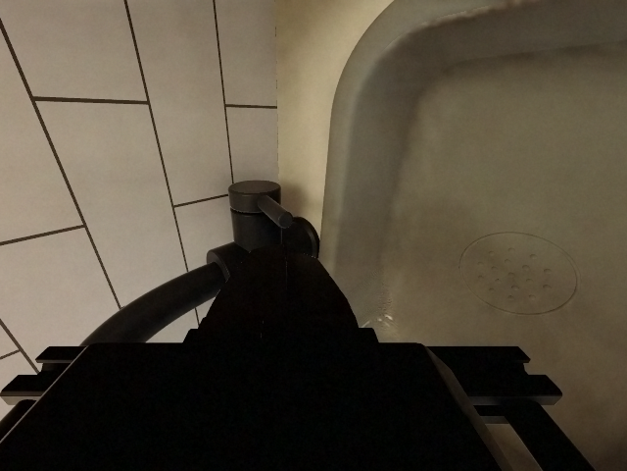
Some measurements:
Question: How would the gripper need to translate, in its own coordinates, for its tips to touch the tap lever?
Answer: Left by 0.9 cm / up by 1.4 cm / forward by 3.4 cm.

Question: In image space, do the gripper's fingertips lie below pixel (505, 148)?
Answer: Yes.

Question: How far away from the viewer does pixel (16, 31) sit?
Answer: Roughly 7.8 cm.

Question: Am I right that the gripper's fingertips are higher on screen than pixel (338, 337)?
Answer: Yes.

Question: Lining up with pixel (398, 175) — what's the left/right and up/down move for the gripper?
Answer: Right by 6.9 cm / up by 1.6 cm.

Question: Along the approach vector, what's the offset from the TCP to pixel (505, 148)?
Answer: Roughly 5.8 cm.

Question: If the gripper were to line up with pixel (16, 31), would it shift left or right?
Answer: Left.

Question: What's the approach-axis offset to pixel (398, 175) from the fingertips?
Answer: Roughly 8.2 cm.

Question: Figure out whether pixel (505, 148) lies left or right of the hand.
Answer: Right.

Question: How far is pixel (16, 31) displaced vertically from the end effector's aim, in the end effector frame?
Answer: Up by 7.5 cm.

